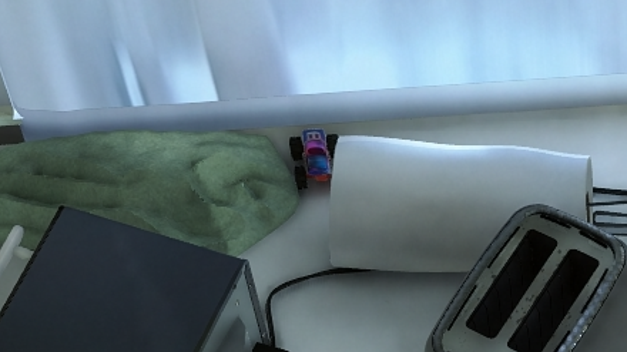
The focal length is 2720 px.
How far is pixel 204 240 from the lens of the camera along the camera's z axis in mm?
3015

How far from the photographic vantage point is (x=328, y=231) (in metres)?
3.02

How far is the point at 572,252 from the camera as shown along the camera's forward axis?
9.065ft

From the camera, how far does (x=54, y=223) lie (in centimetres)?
281.7

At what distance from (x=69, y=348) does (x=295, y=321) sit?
0.32m

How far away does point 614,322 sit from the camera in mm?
2743

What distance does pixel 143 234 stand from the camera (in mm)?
2794

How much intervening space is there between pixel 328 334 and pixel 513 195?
0.25 meters

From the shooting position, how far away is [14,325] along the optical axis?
9.020 feet

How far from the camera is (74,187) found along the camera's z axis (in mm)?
3036

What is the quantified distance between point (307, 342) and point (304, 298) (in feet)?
0.18

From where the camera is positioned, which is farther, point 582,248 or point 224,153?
point 224,153

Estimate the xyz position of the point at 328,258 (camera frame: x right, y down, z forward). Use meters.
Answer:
(0.017, 0.091, 2.999)

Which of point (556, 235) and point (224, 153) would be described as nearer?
point (556, 235)

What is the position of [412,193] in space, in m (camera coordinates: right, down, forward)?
(0.106, 0.018, 2.910)

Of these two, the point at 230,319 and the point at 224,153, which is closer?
the point at 230,319

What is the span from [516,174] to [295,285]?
0.910ft
